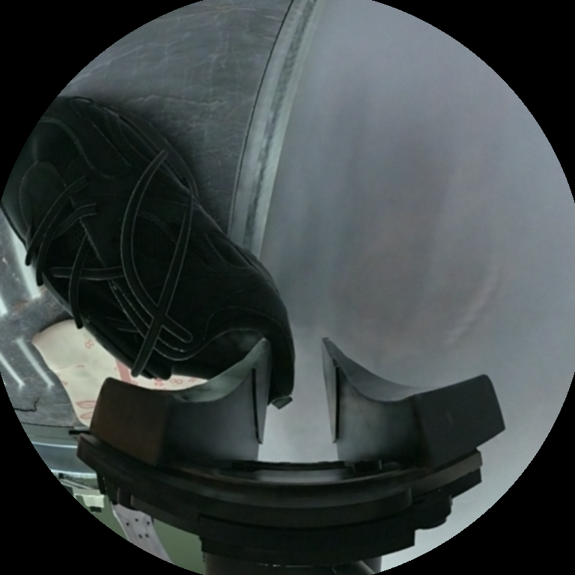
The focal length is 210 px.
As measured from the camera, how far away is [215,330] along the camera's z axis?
3.57 inches

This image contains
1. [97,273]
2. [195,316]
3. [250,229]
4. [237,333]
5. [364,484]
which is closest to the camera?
[364,484]

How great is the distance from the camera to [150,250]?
7.4cm

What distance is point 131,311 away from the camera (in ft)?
0.21

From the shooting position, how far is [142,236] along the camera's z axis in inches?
2.80

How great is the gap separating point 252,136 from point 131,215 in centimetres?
15.9

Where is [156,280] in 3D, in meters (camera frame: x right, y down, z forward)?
(-0.054, -0.003, 0.072)

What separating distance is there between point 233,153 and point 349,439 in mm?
190

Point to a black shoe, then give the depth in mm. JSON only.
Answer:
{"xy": [121, 207], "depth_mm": 62}

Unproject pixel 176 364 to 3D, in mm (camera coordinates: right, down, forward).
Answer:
(-61, 42, 96)

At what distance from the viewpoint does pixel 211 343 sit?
165mm

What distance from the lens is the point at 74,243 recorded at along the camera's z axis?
0.06 metres

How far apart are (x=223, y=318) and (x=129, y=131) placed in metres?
0.12

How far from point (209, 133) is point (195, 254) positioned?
0.331ft

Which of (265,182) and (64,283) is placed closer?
(64,283)

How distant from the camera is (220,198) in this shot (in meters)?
0.15

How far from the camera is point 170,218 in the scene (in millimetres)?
81
